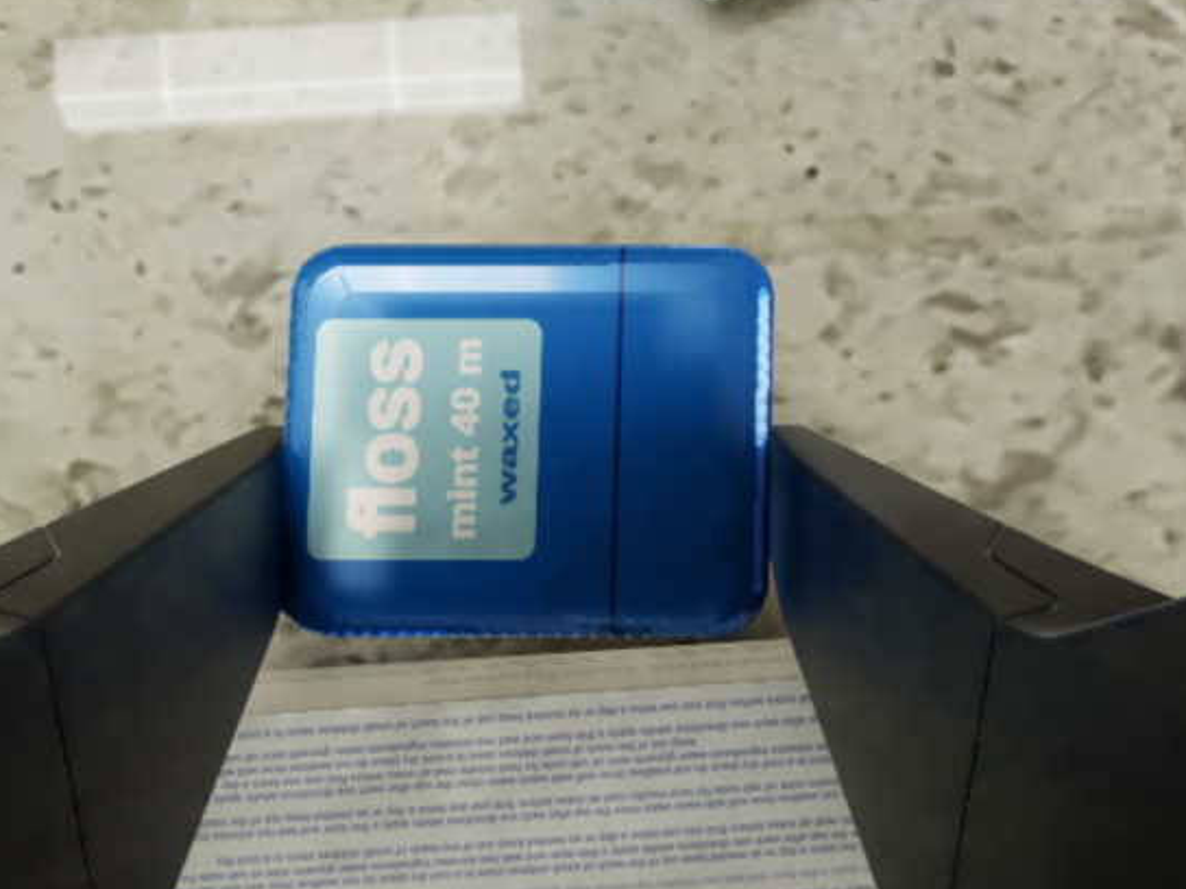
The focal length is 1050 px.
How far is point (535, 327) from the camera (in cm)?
10.7
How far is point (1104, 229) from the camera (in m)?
0.186
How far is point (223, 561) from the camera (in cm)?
9.5
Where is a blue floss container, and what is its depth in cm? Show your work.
Position in the image: (515, 391)
Edges: (283, 441), (771, 441)
Apparent size = 771 - 283 = 488 px
Physical size ≈ 5.0 cm
Depth = focal length * physical size / apparent size = 1050 * 5.0 / 488 = 10.8 cm
